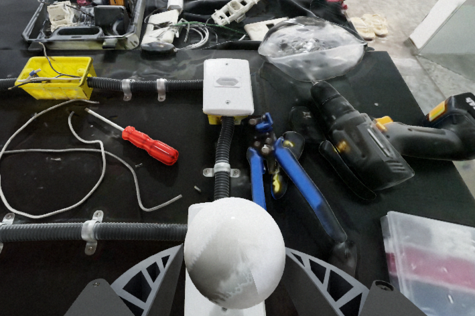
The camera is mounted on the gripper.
What's the light bulb at (248, 262)'s width?
5.4 cm

